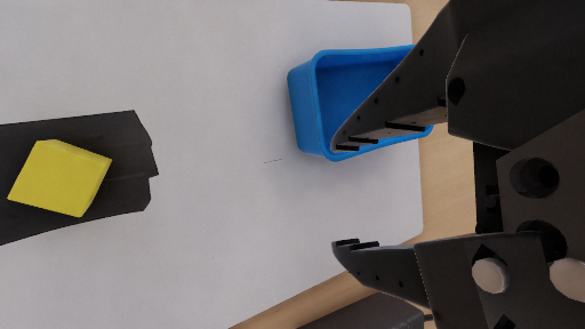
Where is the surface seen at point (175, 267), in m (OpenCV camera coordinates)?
(-0.068, 0.060, 0.162)

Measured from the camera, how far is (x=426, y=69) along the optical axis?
0.07m

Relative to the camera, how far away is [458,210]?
0.30 metres

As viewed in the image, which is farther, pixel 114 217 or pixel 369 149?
pixel 369 149

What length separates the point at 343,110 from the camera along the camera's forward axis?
20.2 cm

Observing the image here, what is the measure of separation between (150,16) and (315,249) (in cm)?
17.9

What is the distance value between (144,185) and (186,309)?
8.0cm

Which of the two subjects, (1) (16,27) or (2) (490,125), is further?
(1) (16,27)

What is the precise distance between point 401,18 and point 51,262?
276mm

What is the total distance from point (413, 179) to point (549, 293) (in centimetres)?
22.8

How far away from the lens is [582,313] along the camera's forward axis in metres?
0.03

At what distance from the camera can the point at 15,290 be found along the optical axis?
0.13m

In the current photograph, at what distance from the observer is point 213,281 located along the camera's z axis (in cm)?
17.3

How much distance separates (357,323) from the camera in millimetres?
211

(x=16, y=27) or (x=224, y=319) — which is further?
(x=224, y=319)

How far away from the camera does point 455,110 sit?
0.05 m

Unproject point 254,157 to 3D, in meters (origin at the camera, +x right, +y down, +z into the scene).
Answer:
(-0.024, -0.005, 0.177)
